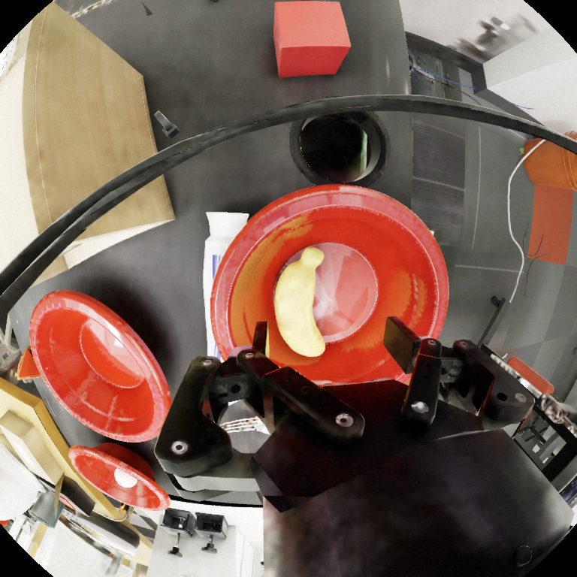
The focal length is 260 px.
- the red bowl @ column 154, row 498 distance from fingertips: 41.2 centimeters
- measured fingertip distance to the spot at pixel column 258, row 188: 11.4 centimeters
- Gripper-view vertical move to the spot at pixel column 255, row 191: up
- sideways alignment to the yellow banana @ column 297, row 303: left 1.8 centimeters
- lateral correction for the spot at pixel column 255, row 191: left
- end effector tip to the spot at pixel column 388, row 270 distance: 7.4 centimeters
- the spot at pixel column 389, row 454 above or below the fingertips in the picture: below
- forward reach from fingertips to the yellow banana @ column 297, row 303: 2.1 centimeters
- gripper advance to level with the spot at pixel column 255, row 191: 4.9 centimeters
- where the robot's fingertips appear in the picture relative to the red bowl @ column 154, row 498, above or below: above
